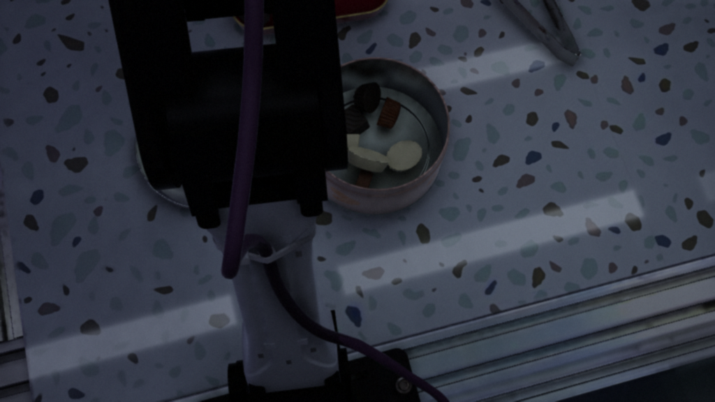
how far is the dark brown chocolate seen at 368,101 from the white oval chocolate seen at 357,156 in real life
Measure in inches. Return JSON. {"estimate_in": 2.7}
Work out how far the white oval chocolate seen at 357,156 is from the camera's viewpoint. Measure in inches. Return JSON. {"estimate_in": 28.0}
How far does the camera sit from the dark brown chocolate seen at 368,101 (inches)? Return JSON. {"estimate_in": 29.5}
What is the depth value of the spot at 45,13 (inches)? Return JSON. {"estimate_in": 31.6}
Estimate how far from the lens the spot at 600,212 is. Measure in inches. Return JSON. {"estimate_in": 29.4}
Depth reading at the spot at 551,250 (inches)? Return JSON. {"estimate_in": 28.8}
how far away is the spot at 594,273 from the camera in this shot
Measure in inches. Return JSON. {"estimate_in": 28.6}
